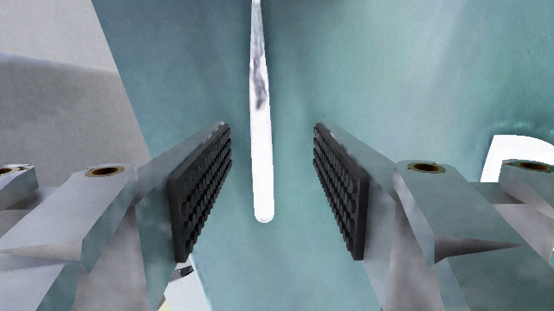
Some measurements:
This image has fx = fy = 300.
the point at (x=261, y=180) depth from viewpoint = 158 millimetres
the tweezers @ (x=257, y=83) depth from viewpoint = 144 millimetres
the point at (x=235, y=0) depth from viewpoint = 145 millimetres
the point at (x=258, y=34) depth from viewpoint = 138 millimetres
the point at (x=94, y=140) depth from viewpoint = 259 millimetres
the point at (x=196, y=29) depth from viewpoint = 147 millimetres
